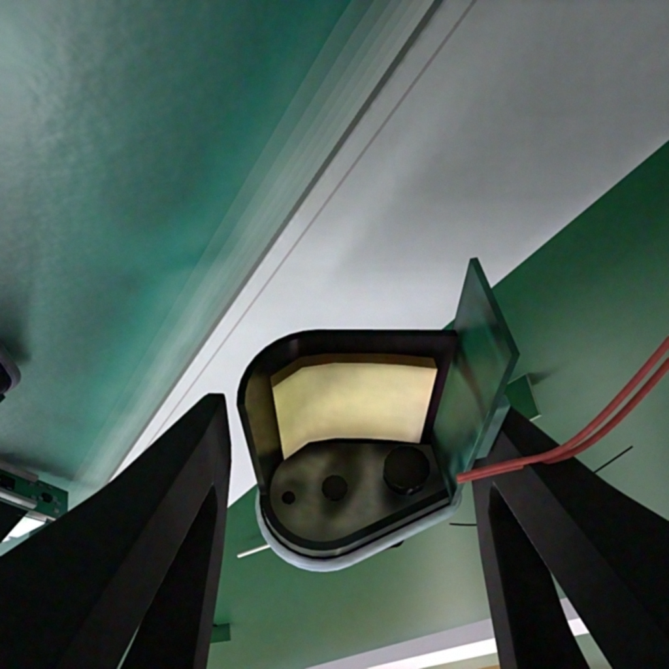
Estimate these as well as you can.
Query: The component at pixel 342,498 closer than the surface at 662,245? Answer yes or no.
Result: Yes
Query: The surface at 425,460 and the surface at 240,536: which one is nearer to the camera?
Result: surface at 425,460
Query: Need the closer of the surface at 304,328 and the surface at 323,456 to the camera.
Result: surface at 323,456
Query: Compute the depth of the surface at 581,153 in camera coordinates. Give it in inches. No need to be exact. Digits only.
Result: 5
